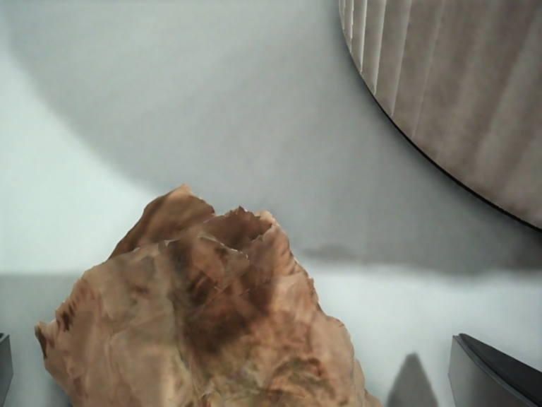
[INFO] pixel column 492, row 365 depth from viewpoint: 4 inches
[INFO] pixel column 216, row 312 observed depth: 4 inches
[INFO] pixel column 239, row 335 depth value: 4 inches
